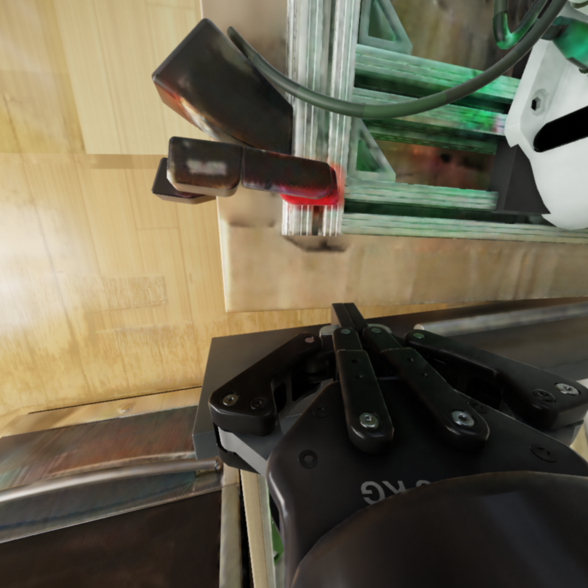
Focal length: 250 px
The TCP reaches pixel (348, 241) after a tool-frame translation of 0.02 m to the right, 0.04 m up and 0.07 m forward.
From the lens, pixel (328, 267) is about 0.23 m away.
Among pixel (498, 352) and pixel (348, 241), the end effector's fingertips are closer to pixel (348, 241).
